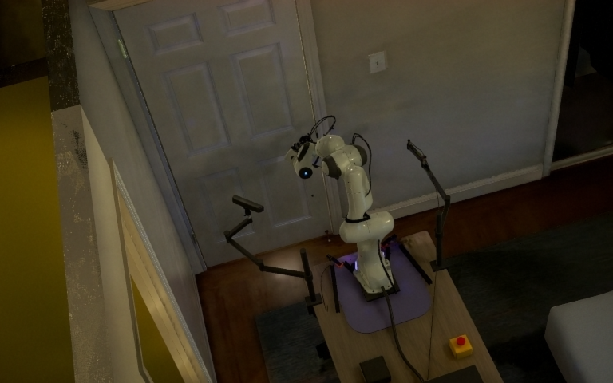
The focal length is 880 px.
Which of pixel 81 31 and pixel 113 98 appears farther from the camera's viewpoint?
pixel 113 98

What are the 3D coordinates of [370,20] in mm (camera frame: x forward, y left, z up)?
(4265, -311, 829)

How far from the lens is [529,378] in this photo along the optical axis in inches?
185.95

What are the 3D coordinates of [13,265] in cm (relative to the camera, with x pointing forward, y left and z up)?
(373.0, 123.9, -31.3)

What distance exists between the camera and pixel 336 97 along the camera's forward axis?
4600 mm

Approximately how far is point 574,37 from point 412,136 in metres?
1.051

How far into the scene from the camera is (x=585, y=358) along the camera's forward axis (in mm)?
4176

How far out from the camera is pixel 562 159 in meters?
5.639

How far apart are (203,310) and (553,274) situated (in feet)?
6.781

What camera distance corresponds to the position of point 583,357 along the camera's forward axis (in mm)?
4181

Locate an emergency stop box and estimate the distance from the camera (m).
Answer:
(462, 342), 3.974 m

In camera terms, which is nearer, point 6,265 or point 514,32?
point 6,265

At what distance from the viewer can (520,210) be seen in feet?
17.812

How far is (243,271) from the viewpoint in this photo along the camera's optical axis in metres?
5.395

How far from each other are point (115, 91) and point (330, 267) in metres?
1.364

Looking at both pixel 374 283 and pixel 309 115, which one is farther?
pixel 309 115

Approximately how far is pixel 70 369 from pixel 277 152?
1556mm

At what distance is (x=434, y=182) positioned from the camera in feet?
14.081

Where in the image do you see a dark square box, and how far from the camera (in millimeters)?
[371,375], 3965 millimeters
